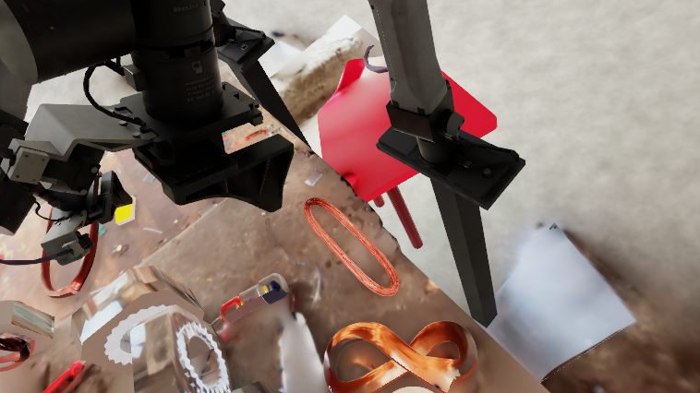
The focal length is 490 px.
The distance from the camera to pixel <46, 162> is 12.1 inches.
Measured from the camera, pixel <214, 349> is 26.6 inches away.
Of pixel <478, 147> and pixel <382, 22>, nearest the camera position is pixel <382, 22>.
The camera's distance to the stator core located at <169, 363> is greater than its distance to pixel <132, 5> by 10.1 inches.
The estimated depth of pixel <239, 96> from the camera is 16.1 inches.
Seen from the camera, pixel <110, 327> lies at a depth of 25.2 inches.
